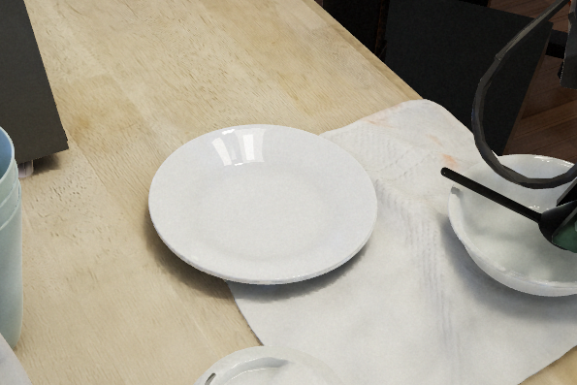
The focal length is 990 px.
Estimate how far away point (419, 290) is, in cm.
70.5
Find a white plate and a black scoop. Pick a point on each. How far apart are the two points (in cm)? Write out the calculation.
White plate: pixel (286, 182), depth: about 78.3 cm
Black scoop: pixel (553, 219), depth: about 70.7 cm
Offset in the image plane: about 18.9 cm
Depth offset = 78.3 - 70.7 = 7.6 cm
Total distance = sqrt(offset in the image plane^2 + depth offset^2) = sqrt(18.9^2 + 7.6^2) = 20.4 cm
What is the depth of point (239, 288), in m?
0.708
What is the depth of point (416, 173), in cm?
79.2
